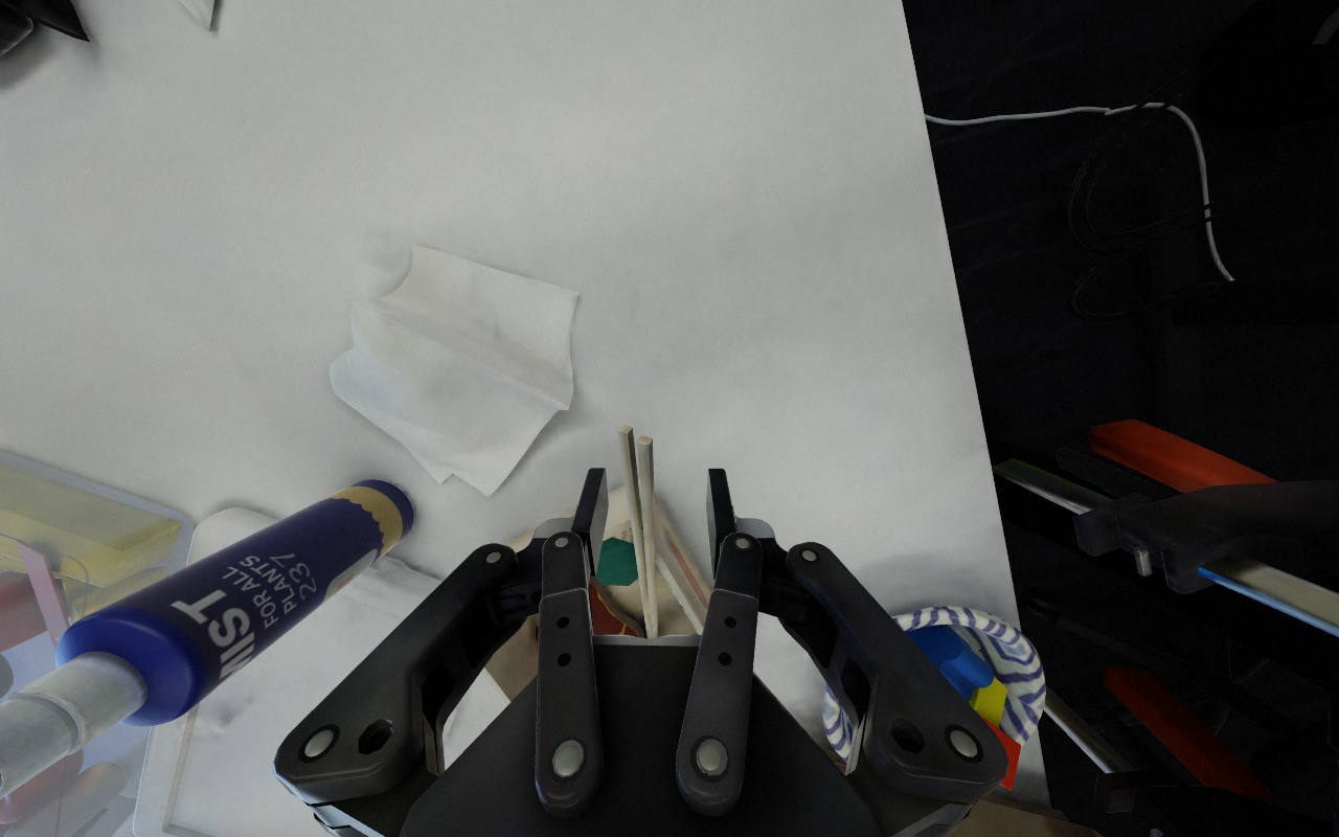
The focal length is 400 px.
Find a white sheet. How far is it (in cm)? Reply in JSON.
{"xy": [415, 372], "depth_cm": 20.6}
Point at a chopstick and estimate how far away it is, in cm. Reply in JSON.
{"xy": [634, 505], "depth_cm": 19.3}
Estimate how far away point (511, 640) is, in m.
0.269
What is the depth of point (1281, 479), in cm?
108.1
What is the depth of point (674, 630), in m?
0.301
